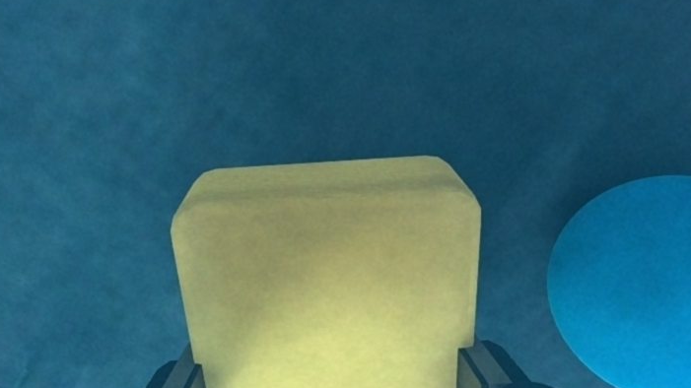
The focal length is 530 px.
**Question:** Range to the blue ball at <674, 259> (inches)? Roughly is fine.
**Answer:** 5in.

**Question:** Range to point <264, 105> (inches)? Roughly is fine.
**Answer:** 7in.

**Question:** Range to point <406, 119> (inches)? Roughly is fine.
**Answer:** 7in.

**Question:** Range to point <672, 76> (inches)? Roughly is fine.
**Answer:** 6in.

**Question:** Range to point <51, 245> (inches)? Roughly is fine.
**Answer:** 8in.

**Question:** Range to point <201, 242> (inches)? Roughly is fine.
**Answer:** 5in.

